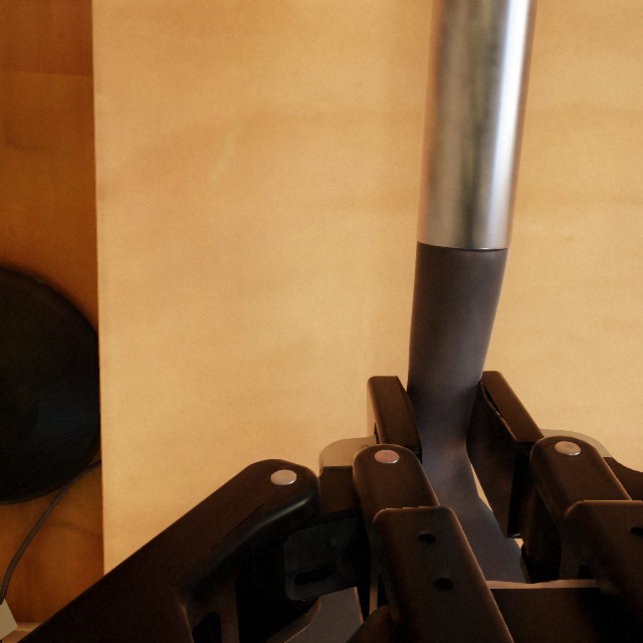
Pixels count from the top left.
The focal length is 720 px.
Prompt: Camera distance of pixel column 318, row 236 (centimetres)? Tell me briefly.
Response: Pixel column 318, row 236 is at a depth of 20.6 centimetres.

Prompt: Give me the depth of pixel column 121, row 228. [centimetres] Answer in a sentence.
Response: The z-distance from the camera to pixel column 121, row 228 is 20.3 centimetres.

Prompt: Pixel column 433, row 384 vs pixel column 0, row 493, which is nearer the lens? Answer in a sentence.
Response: Of pixel column 433, row 384 and pixel column 0, row 493, the one in front from the camera's view is pixel column 433, row 384.

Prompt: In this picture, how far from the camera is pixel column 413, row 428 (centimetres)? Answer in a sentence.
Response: From the lens, pixel column 413, row 428 is about 14.1 centimetres away.

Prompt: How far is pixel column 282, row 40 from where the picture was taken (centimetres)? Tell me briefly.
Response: Pixel column 282, row 40 sits 19.0 centimetres from the camera.

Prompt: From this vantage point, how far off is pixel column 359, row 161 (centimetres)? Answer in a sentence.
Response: From where the picture was taken, pixel column 359, row 161 is about 20.0 centimetres away.

